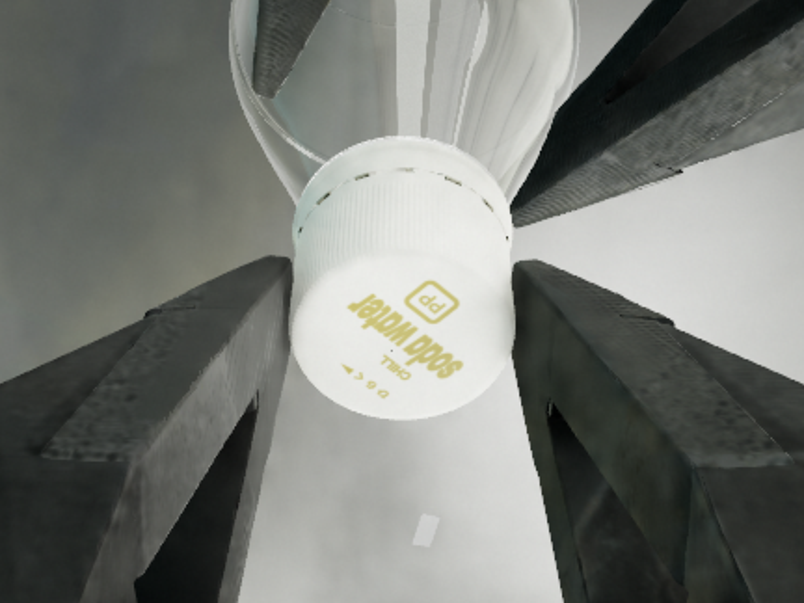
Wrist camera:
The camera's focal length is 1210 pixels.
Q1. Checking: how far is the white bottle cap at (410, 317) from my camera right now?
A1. 15.5 cm

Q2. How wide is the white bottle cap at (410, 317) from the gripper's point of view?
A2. 2.8 cm

